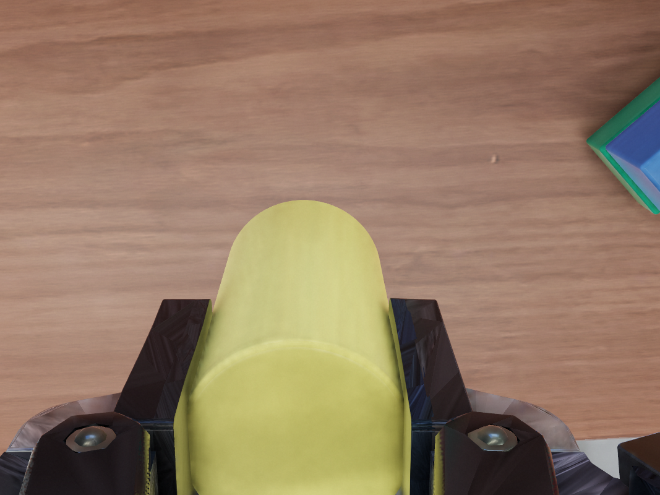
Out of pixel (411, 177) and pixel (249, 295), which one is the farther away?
pixel (411, 177)
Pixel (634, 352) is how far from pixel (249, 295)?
0.207 m
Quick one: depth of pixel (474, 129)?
0.262 m
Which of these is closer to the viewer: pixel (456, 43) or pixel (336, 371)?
pixel (336, 371)
